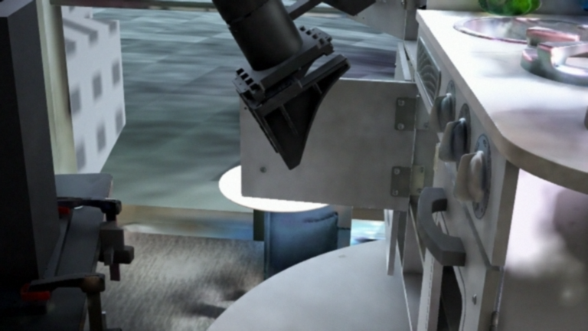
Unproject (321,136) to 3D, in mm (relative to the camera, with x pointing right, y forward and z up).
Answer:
(37, 942, 40)

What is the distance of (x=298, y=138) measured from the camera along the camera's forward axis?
0.68 m

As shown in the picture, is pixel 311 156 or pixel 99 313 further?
pixel 311 156

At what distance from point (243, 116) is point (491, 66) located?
442mm

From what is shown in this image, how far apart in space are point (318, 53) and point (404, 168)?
1.096ft

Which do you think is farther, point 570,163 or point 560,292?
point 560,292

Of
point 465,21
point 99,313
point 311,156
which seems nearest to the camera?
point 465,21

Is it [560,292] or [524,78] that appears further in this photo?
[524,78]

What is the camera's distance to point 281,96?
2.090 ft

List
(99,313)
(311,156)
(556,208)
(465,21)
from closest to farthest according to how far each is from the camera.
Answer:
(556,208) → (465,21) → (99,313) → (311,156)

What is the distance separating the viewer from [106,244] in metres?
1.05

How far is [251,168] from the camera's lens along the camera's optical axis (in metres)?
0.98

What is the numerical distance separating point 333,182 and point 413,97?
0.16 meters

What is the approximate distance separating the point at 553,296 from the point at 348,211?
76.94 inches

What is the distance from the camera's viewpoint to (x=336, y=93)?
36.07 inches

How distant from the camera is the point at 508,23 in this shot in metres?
0.81

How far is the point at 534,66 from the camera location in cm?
55.5

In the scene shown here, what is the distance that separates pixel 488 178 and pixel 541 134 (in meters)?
0.06

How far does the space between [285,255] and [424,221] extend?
1.96 meters

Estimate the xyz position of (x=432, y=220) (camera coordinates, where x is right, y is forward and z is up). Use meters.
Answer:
(0.113, 0.559, -0.044)

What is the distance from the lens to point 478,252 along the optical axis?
469 mm

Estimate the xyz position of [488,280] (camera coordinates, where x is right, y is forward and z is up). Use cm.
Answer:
(12.5, 44.4, -7.4)

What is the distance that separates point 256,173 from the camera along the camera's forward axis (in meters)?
0.98
